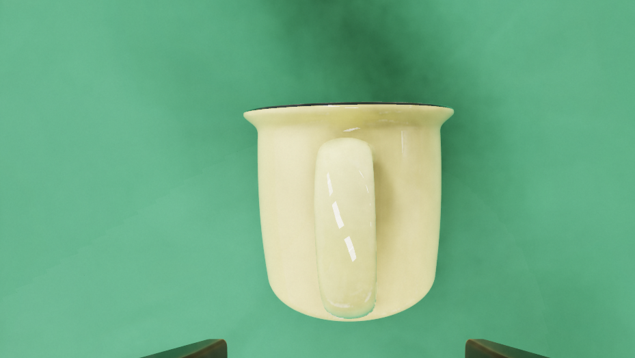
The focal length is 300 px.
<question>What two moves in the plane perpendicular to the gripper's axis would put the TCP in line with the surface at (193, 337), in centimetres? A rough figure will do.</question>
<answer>Left: 11 cm; down: 7 cm.</answer>
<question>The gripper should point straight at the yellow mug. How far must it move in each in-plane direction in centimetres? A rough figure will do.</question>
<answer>Right: 0 cm; up: 5 cm.</answer>
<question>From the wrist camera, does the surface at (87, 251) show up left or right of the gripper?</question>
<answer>Left.</answer>
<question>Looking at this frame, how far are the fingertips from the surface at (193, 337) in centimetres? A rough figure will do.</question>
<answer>18 cm.</answer>
